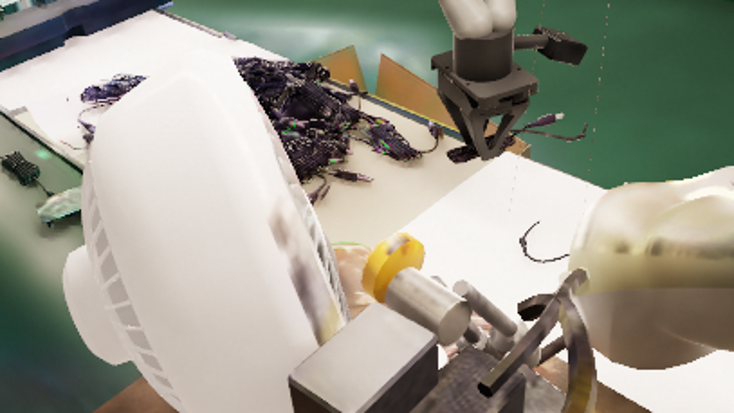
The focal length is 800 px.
* **the green circuit board at <62, 210> distance to camera (cm):** 92.3
* **the dark tray at <58, 42> depth (cm):** 131.3
* **the white desk fan at <183, 242> camera distance (cm):** 40.1
* **sensor-to-spot at <675, 179> distance (cm):** 213.5
* **the spot at <112, 101> camera range (cm):** 114.7
* **camera-to-spot at <448, 242> distance (cm):** 84.1
* **distant one of the spot at <626, 202>, the spot at <614, 154>:** spot at <614, 154>
* **farther one between the spot at <733, 141> and the spot at <168, 96>:** spot at <733, 141>
